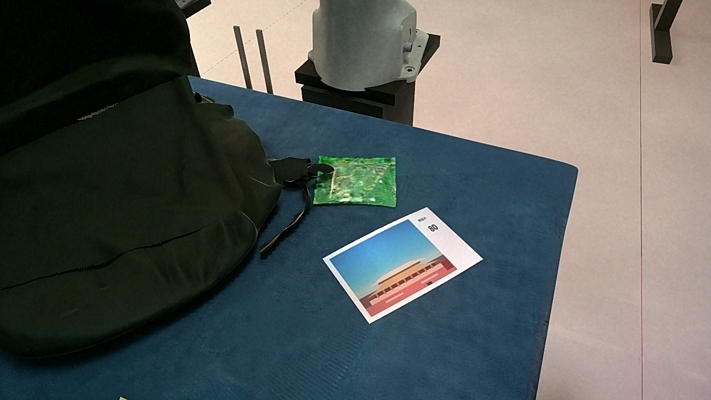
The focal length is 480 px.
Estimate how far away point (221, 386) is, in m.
0.41
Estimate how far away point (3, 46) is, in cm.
43.1
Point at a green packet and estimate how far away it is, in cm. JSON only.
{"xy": [377, 173], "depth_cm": 58.7}
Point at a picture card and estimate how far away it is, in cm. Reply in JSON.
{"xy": [372, 284], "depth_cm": 47.4}
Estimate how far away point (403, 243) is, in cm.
51.1
